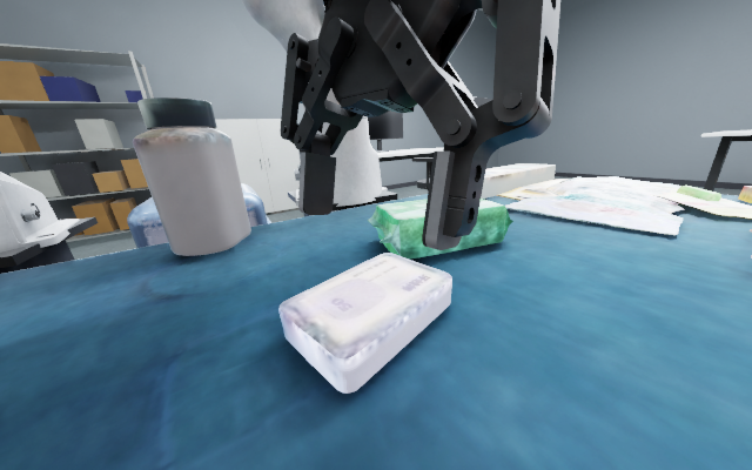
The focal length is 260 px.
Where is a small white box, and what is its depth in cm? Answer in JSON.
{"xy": [376, 317], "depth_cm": 12.8}
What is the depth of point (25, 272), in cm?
26.7
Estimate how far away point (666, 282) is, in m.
0.181
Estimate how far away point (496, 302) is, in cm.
17.1
